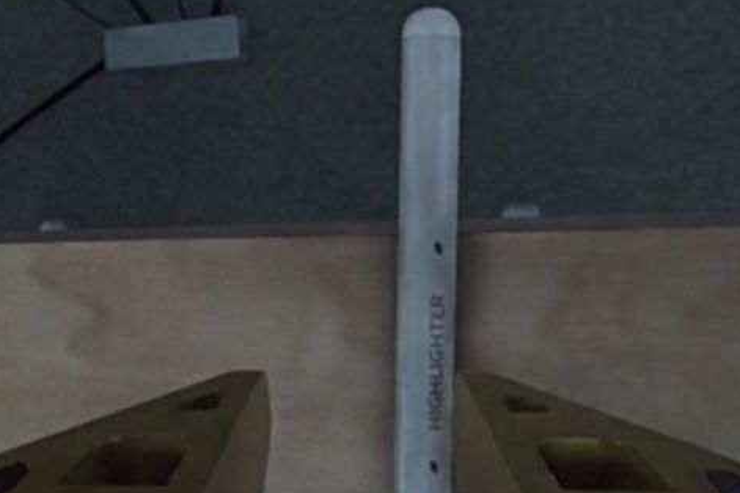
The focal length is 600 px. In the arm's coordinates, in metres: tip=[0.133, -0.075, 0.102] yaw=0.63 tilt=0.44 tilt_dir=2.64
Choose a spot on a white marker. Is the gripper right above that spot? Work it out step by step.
White marker: pixel (418, 73)
Where the gripper would land: (399, 313)
Error right in the image ≈ 0.005 m
Error up in the image ≈ 0.054 m
Image right, in the arm's axes = (cos(yaw), sin(yaw)) = (cos(0.63), sin(0.63)) = (0.808, 0.589)
Image up, in the arm's axes = (-sin(yaw), cos(yaw)) = (-0.589, 0.808)
Move = error right · image right + error up · image up = 0.005 · (0.808, 0.589) + 0.054 · (-0.589, 0.808) = (-0.028, 0.047) m
Target = tip + move = (0.133, -0.075) + (-0.028, 0.047) = (0.105, -0.028) m
Length of the move = √((-0.028)² + 0.047²) = 0.055 m
Lined up (within 0.02 m)? 0.055 ≥ 0.02, so no
